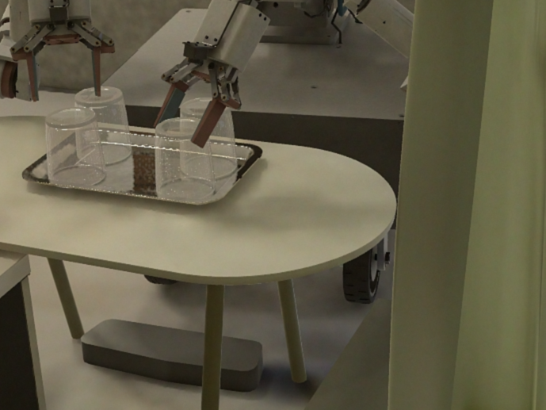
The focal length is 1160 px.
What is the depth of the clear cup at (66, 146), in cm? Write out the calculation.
Physical span ≈ 7.6 cm
Opposite edges: (45, 148), (101, 144)
Apparent span = sqrt((101 - 45)^2 + (148 - 144)^2) = 56 px
Depth = focal length * physical span / apparent span = 1160 * 7.6 / 56 = 157.4 cm
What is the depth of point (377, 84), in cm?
196.8
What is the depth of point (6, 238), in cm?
147.7
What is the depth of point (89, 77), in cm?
307.8
